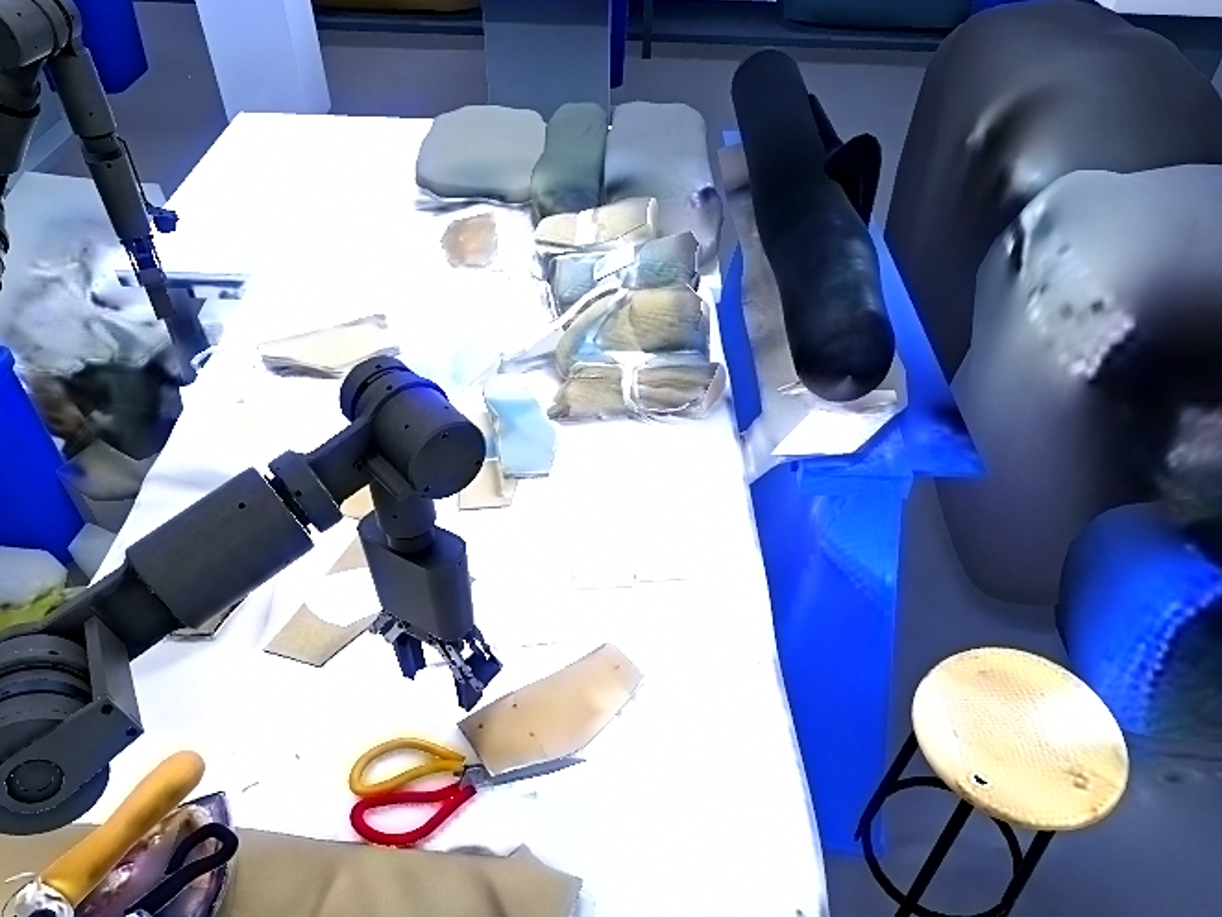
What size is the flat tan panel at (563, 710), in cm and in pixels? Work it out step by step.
Physical size ≈ 18.9 cm
Edges: (478, 755), (639, 671)
Size in the image = √((639 − 478)² + (755 − 671)²) = 182 px
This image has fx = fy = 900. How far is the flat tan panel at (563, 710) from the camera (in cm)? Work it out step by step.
Depth = focal length × physical size ÷ size in the image = 900 × 18.9 ÷ 182 = 93.5 cm
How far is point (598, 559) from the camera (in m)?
1.07
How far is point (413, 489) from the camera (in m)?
0.59
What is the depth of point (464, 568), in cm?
74.2
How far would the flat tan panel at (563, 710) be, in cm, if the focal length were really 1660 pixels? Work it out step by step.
Depth = focal length × physical size ÷ size in the image = 1660 × 18.9 ÷ 182 = 172.4 cm
